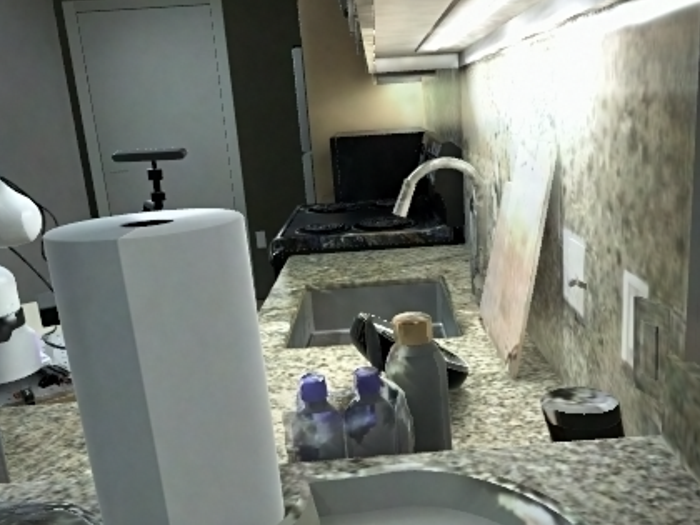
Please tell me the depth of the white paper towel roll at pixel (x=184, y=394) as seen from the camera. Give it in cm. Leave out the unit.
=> 51.6
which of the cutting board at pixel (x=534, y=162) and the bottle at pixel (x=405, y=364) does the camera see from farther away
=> cutting board
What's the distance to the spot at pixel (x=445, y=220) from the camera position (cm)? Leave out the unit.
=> 224.7
